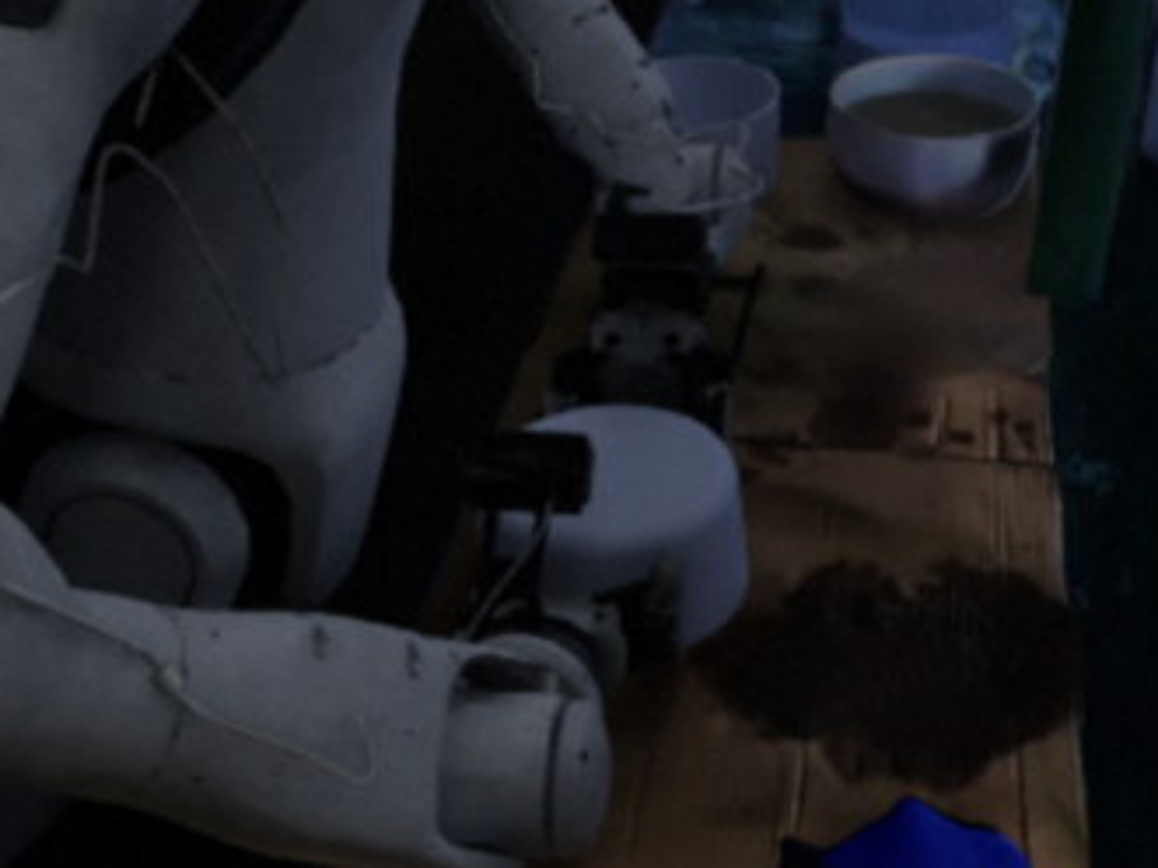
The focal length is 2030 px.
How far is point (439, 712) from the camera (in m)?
0.884
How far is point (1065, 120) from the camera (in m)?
1.450
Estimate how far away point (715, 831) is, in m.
1.064
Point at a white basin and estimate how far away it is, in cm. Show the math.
Location: (949, 124)
Opposite edges: (825, 140), (1034, 140)
Apparent size = 1034 - 825 = 209 px
Real size ≈ 16.4 cm
Depth = focal length · real size / apparent size = 2030 · 16.4 / 209 = 159.3 cm
